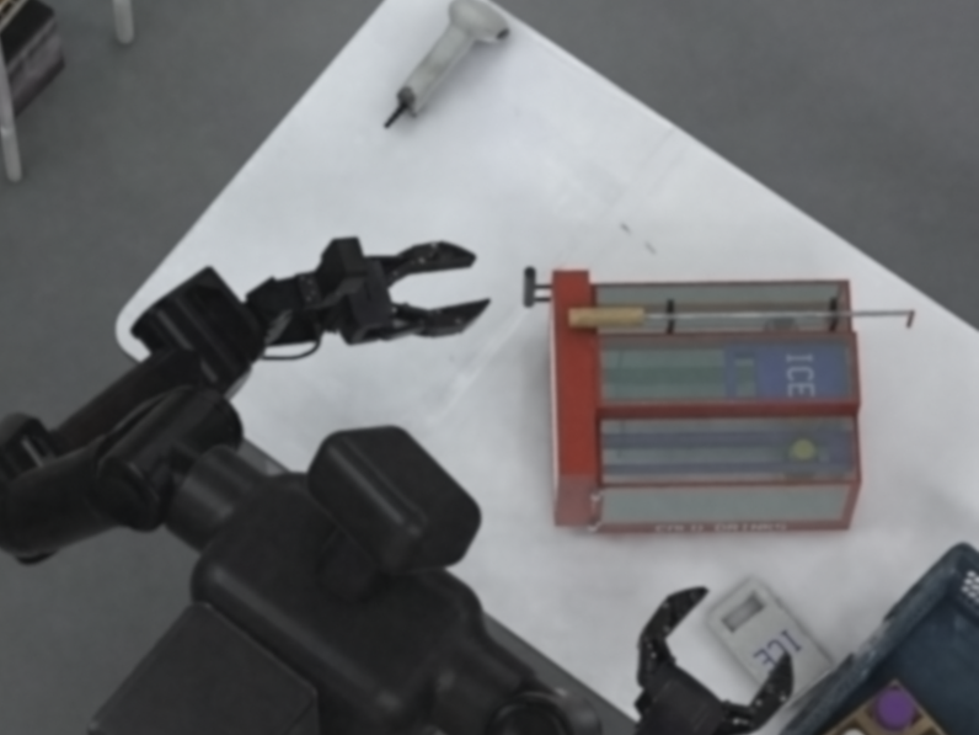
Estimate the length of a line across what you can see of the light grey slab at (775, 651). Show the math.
Actual span ≈ 13.2 cm
Endpoints: (728, 598), (809, 689)
Span in the image = √((809 - 728)² + (689 - 598)²) = 122 px
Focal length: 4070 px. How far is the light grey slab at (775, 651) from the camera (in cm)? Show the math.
Distance from the camera = focal length × actual span / span in the image = 4070 × 13.2 / 122 = 440.4 cm
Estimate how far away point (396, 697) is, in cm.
374.9
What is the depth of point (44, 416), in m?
5.389
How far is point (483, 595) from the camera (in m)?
4.496
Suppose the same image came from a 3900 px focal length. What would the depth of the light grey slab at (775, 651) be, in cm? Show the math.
Distance from the camera = focal length × actual span / span in the image = 3900 × 13.2 / 122 = 422.0 cm
